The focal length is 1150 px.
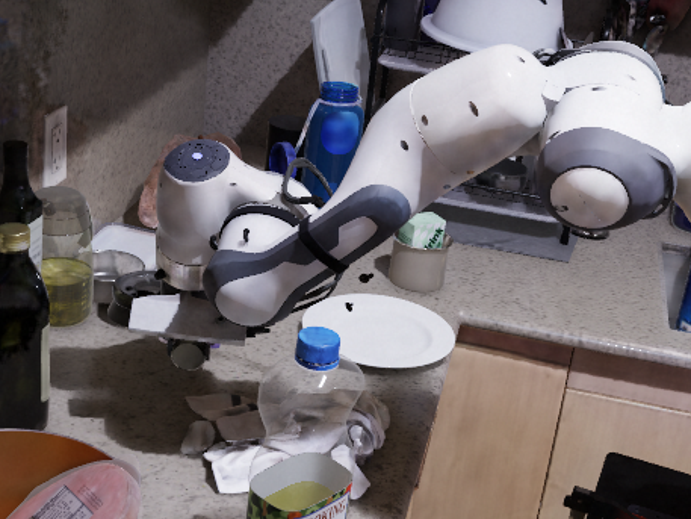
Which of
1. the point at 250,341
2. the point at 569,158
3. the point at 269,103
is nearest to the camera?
the point at 569,158

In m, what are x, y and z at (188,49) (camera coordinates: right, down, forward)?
(-0.303, -0.405, 2.223)

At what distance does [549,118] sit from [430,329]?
0.678 meters

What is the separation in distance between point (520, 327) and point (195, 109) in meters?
0.905

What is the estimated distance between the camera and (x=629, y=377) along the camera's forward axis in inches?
71.41

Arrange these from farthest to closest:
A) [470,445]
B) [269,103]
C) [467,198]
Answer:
[269,103] → [467,198] → [470,445]

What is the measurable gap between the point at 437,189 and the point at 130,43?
92.9cm

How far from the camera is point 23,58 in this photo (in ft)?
4.979

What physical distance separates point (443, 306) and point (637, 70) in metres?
0.787

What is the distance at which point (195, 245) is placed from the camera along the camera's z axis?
128.4 cm

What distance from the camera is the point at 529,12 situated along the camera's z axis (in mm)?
1972

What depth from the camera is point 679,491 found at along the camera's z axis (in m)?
1.570

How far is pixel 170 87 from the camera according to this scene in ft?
7.047

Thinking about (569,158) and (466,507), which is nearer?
(569,158)

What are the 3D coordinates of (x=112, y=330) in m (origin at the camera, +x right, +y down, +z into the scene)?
(-0.325, 0.099, 1.620)

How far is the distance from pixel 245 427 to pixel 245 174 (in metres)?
0.319

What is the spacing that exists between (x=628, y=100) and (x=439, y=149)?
0.586 feet

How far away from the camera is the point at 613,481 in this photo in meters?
1.572

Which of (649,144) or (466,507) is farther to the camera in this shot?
(466,507)

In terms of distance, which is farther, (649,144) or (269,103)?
(269,103)

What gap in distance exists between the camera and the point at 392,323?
1728 mm

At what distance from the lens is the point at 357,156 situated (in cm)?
113.4

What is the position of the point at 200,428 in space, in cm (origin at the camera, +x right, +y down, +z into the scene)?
(-17.5, 20.4, 139.8)
